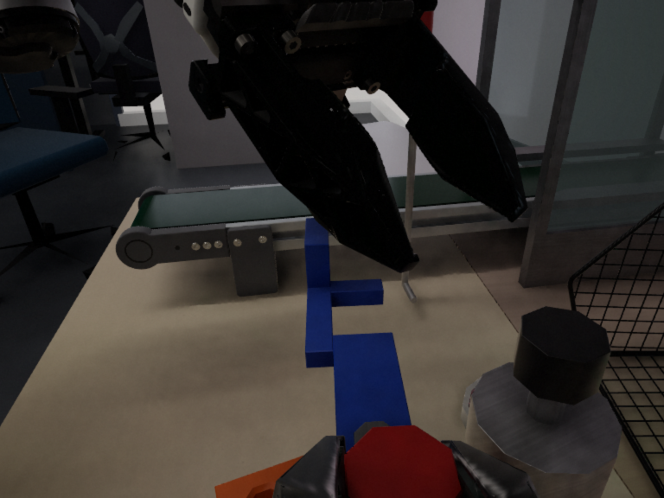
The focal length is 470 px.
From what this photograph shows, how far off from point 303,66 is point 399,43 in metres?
0.034

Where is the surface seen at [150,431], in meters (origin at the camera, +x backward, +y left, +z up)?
(-0.333, 0.125, -0.126)

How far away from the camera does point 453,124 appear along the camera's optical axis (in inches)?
5.89

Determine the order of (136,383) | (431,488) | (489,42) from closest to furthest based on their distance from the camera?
(431,488) → (136,383) → (489,42)

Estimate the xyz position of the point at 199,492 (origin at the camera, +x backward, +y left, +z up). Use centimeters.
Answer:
(-29.2, 8.0, -14.8)

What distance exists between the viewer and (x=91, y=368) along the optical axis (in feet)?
1.278

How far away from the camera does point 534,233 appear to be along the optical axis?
43.3 centimetres

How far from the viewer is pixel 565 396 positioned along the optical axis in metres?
0.111

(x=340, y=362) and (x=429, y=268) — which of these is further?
(x=429, y=268)

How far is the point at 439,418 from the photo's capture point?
33.2cm

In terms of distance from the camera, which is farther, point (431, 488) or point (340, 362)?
point (340, 362)

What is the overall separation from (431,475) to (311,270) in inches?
3.78

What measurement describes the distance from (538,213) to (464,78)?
31.4 centimetres

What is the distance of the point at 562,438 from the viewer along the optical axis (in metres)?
0.120

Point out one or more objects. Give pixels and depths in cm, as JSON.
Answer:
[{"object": "green conveyor", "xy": [169, 230], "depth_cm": 43.1}, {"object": "hook", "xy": [409, 220], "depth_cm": 41.1}]

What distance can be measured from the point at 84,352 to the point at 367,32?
1.205 feet

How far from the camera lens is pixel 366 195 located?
0.114 meters

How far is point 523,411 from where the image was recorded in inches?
5.07
